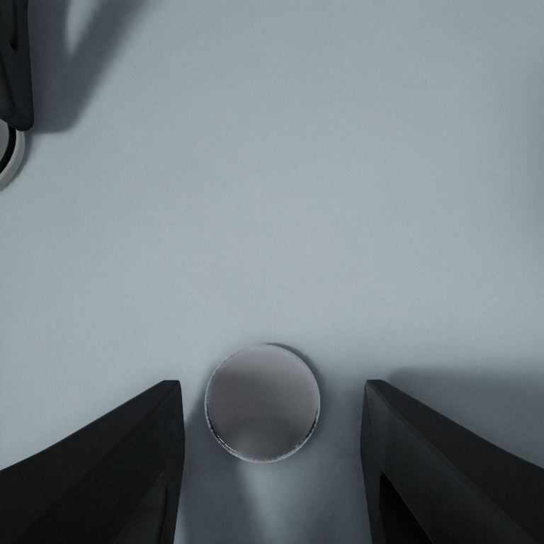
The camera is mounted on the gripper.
Question: Quick one: depth of the spot at pixel (126, 511) (cm)? Number only.
Answer: 5.4

Question: Quick one: depth of the spot at pixel (207, 406) (cm)? Number only.
Answer: 8.9

Question: Quick one: depth of the spot at pixel (434, 412) (cm)? Number only.
Answer: 6.3

Question: Quick one: depth of the spot at pixel (419, 460) (cm)? Number only.
Answer: 5.4

